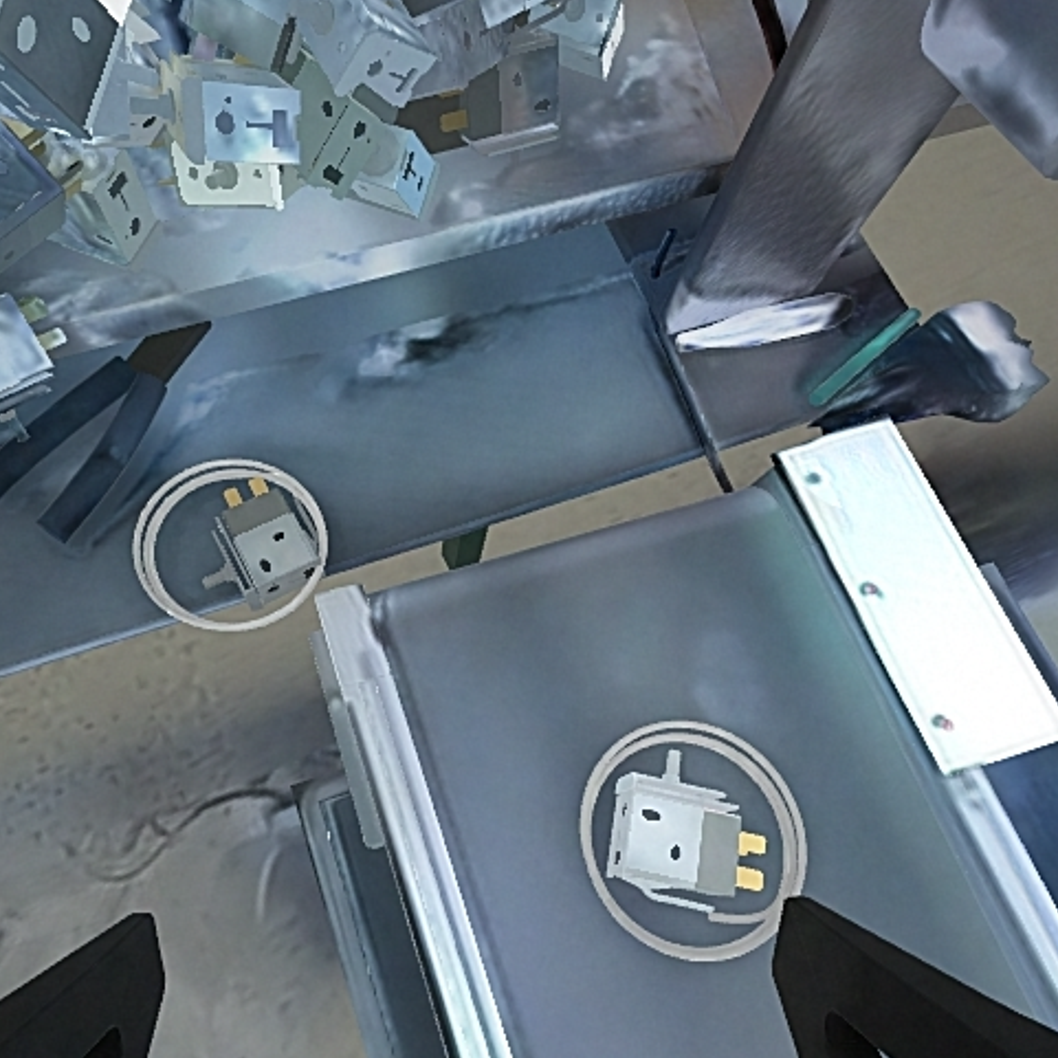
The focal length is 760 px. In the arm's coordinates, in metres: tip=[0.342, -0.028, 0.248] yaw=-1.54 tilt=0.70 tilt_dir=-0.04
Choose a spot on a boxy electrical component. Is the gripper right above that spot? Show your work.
Boxy electrical component: at (669, 834)
Going straight down, the gripper lands at: (424, 903)
Offset right in the picture ~ 0.088 m
Offset up in the picture ~ 0.023 m
Picture right, in the arm's axes = (cos(yaw), sin(yaw)) = (cos(-1.54), sin(-1.54)) = (0.031, -1.000)
Picture up, in the arm's axes = (-sin(yaw), cos(yaw)) = (1.000, 0.031)
Move = offset right * picture right + offset up * picture up = 0.088 * (0.031, -1.000) + 0.023 * (1.000, 0.031) = (0.026, -0.087) m
Target = tip + move = (0.342, -0.028) + (0.026, -0.087) = (0.368, -0.115) m
Distance to move = sqrt(0.026**2 + (-0.087)**2) = 0.091 m
Lined up (within 0.02 m)? 0.091 >= 0.02, so no
